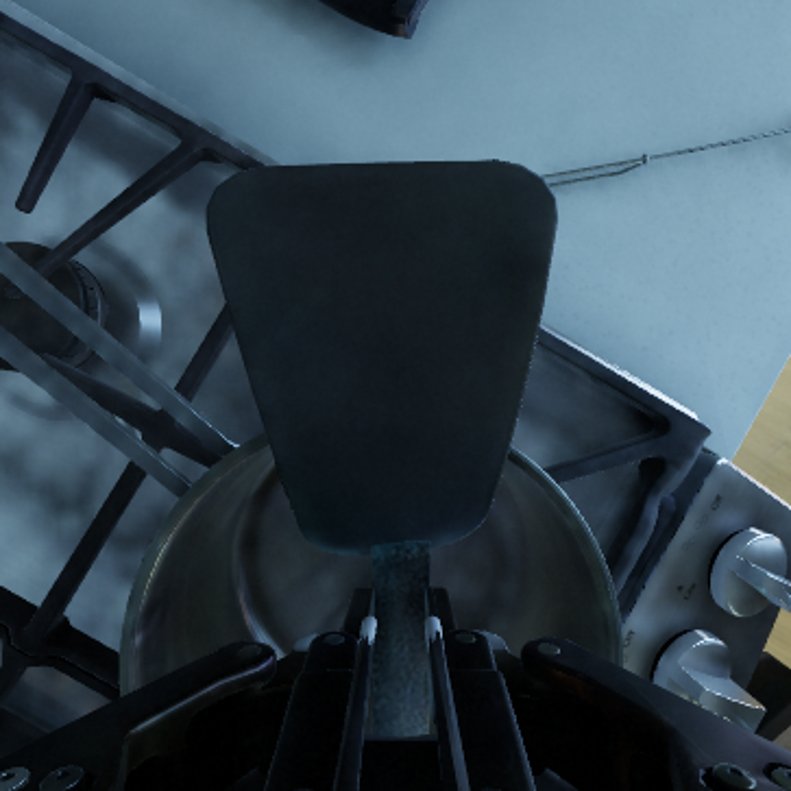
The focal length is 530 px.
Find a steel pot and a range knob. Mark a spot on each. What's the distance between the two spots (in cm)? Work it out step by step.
Steel pot: at (188, 598), depth ≈ 21.4 cm
Range knob: at (744, 569), depth ≈ 28.6 cm
Difference across the image ≈ 27.3 cm
Depth difference = 28.6 - 21.4 = 7.2 cm
Total distance = √(difference across the image² + depth difference²) = √(27.3² + 7.2²) = 28.2 cm
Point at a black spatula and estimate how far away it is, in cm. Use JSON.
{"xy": [415, 428], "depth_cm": 14.8}
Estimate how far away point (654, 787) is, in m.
0.100
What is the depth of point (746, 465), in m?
1.255
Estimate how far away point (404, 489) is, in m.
0.159
